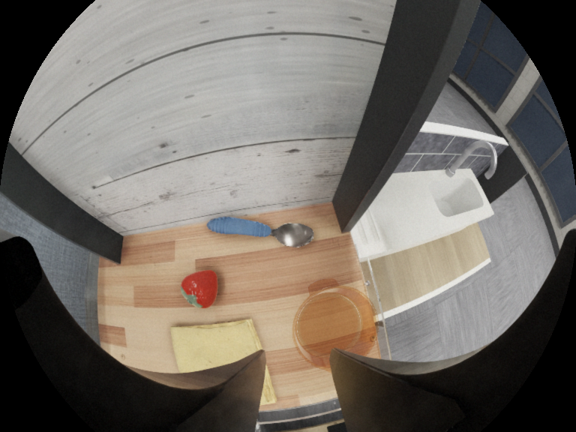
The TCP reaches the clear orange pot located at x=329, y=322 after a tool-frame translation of 4.1 centimeters to the right, 6.6 centimeters down and 9.6 centimeters forward.
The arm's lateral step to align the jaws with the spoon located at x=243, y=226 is 5.9 centimeters to the left.
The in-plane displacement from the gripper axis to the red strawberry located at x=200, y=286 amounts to 9.6 centimeters to the left and 1.7 centimeters down.
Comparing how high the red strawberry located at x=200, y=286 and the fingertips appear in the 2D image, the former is higher.
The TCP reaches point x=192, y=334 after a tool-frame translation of 11.5 centimeters to the left, 7.7 centimeters down and 7.4 centimeters forward.
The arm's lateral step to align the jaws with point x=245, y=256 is 5.7 centimeters to the left.
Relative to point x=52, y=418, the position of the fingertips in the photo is higher.
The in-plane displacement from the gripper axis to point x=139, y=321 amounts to 20.4 centimeters to the left and 8.4 centimeters down.
